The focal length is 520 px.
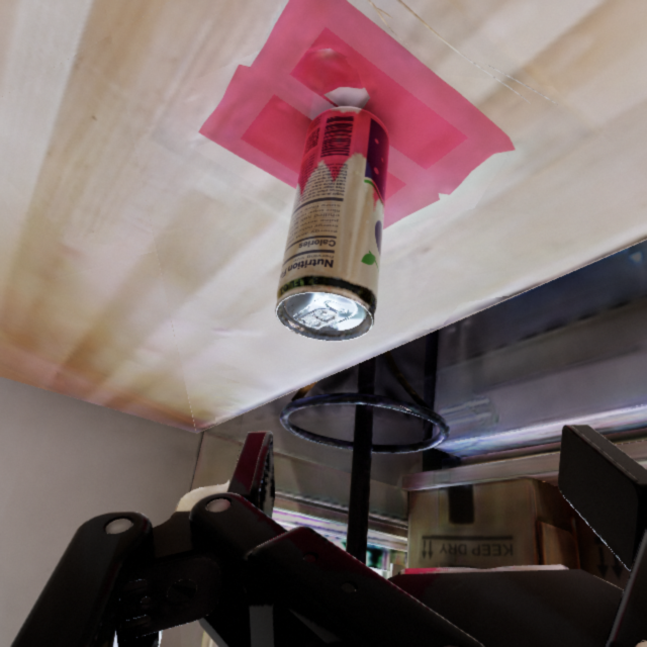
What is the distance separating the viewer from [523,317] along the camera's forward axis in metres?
1.120

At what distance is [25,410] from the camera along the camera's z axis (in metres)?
0.879

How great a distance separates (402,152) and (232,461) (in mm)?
862

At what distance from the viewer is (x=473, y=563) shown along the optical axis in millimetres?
1087

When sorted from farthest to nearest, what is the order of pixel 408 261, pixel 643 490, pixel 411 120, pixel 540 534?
pixel 540 534, pixel 408 261, pixel 411 120, pixel 643 490

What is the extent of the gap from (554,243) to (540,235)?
16 mm

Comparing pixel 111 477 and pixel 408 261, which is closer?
pixel 408 261

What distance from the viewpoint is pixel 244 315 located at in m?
0.572

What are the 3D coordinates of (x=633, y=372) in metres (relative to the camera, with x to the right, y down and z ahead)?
(0.527, 0.083, 0.877)

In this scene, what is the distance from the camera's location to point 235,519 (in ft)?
0.330

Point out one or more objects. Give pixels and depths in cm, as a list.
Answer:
- black pole [362,410]: 99.5 cm
- slim drink can [338,237]: 25.9 cm

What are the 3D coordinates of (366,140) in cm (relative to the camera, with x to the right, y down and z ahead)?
(2.5, -10.5, 29.6)

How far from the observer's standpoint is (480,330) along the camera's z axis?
47.55 inches

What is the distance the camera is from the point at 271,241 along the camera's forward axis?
44.5cm

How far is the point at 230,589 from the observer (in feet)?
0.343

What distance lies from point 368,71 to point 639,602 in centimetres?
28.5

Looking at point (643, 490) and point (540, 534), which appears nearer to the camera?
point (643, 490)

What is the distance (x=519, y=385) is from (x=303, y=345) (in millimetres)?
614
